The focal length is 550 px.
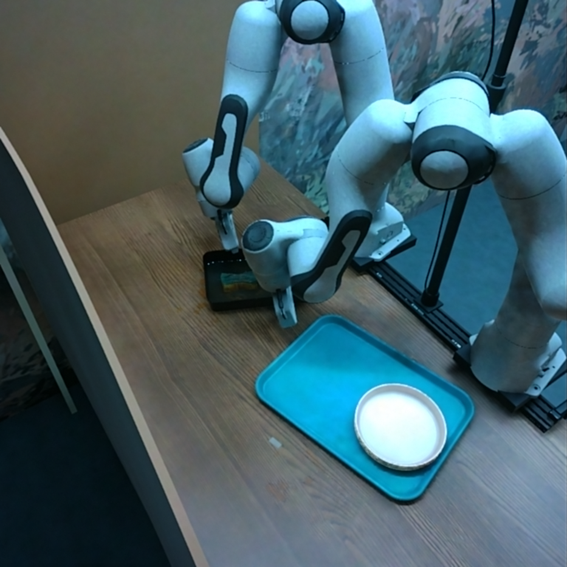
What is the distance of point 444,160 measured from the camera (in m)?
0.771

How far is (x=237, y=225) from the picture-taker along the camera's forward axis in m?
1.593

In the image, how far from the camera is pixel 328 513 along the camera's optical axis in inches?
40.37

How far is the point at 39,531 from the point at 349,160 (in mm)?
1512

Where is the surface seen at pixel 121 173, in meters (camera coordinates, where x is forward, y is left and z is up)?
(1.593, 0.469, 0.320)

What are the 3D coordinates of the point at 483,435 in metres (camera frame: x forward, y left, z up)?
(1.145, -0.417, -0.317)

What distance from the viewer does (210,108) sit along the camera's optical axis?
1.643 meters

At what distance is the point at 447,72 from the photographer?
2240mm

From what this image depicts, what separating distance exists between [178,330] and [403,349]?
53.7 centimetres

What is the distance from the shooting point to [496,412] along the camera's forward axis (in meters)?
1.185

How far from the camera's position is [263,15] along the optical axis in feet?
3.417

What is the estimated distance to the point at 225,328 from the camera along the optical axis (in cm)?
132.5

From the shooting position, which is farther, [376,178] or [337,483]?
[337,483]

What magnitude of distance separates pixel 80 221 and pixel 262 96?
0.738 metres

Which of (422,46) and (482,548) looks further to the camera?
(422,46)

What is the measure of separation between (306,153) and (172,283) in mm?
864

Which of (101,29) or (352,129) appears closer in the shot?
(352,129)
